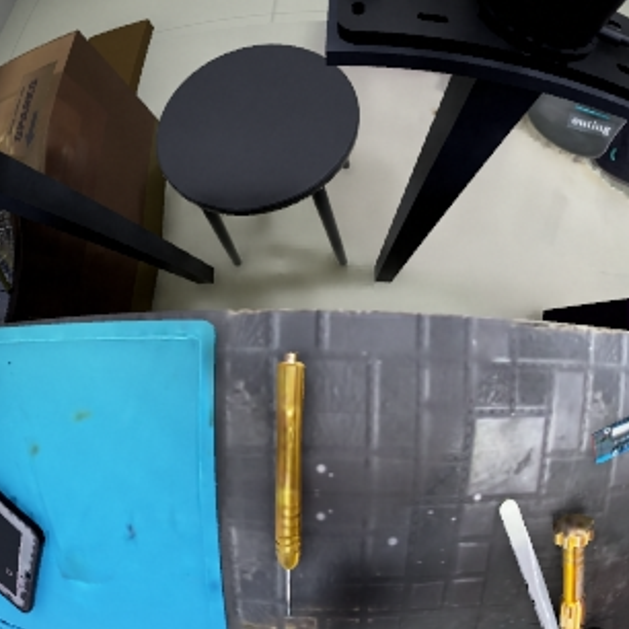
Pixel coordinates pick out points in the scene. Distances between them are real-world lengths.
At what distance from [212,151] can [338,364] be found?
1.706ft

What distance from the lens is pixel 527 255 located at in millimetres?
984

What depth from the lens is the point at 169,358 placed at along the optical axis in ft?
0.52

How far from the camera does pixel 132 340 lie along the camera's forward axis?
0.530 ft

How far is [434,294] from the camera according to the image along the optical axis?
0.99m

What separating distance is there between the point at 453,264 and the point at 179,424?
0.95 metres

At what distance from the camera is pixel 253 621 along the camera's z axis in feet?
0.49

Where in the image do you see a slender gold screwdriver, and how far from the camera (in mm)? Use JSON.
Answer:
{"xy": [292, 397], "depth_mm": 146}

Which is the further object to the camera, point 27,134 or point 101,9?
point 101,9

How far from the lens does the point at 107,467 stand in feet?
0.52

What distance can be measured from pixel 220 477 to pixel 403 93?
3.871 ft

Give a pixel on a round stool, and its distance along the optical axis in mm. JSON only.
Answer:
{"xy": [237, 140], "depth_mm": 568}

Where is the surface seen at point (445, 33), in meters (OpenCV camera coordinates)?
(0.057, -0.137, 0.154)

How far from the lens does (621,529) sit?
139 millimetres

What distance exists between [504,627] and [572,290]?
106.1 cm

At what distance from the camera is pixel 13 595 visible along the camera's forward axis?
0.499 feet

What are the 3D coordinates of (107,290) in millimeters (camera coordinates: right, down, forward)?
(-456, -69, 821)

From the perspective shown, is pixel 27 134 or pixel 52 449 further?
pixel 27 134

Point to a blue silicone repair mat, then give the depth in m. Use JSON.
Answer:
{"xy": [101, 401], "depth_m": 0.161}

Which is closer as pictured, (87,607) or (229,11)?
(87,607)
